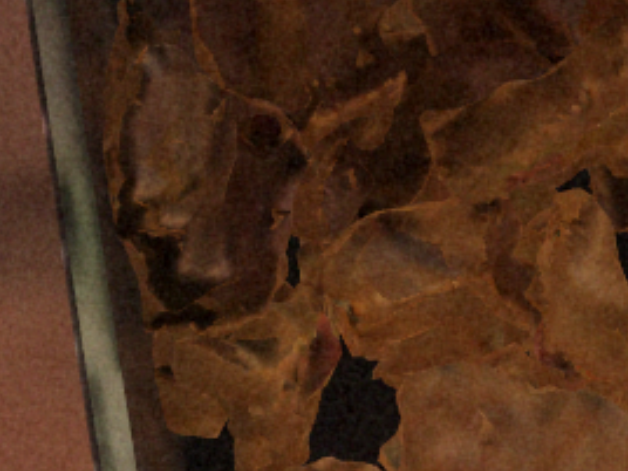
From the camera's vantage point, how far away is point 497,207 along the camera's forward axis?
5.531 ft

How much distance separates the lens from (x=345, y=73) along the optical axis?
1.692 m

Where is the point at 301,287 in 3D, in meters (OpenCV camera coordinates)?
(-0.005, 0.019, 1.720)

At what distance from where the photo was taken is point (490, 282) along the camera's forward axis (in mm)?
1689

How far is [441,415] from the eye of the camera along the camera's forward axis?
164.8cm

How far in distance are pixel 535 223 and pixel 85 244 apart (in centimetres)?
29.2

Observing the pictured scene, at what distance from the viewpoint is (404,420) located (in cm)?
165.0

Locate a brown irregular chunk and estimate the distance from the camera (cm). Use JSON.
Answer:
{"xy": [207, 221], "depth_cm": 165.1}

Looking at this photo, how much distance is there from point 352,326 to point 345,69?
9.2 centimetres

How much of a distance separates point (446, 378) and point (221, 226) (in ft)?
0.313

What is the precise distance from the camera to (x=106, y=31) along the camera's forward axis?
5.809 feet

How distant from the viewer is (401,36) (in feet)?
5.653

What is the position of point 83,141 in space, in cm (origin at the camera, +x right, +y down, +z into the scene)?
(-7.5, -3.0, 152.5)

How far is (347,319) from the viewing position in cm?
169.5

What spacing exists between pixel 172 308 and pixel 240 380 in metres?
0.036
